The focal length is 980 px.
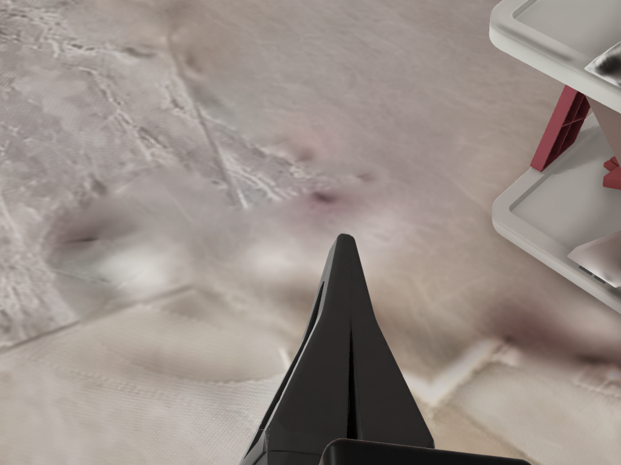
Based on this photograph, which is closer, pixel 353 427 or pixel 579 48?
pixel 353 427

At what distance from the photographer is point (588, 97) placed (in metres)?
0.569

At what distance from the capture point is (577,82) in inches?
22.04

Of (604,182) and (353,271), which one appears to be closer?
(353,271)

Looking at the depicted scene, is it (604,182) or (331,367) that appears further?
(604,182)

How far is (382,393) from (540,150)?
1.715ft

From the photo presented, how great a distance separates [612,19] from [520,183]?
0.192m

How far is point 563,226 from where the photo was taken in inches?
28.48

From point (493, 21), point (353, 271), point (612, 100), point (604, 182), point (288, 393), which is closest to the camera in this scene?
point (288, 393)

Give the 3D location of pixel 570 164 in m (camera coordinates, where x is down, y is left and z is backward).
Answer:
(-0.053, -0.202, -0.759)

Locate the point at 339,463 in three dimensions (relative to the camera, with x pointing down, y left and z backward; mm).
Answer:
(41, -5, -174)

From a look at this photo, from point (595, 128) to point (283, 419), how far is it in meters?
0.587

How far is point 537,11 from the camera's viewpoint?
59.5cm

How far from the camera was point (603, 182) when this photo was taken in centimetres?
72.9

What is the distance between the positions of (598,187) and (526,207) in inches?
2.25

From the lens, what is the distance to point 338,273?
0.287 m

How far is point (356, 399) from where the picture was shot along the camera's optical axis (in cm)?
26.0

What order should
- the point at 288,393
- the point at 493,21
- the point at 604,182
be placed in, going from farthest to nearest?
the point at 604,182
the point at 493,21
the point at 288,393

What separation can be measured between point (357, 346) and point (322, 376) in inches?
0.61

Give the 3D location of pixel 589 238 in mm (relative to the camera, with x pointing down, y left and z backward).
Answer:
(4, -204, -713)

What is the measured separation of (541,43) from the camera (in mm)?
571

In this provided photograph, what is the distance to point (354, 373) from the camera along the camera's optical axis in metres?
0.265

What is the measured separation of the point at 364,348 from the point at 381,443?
0.090 meters
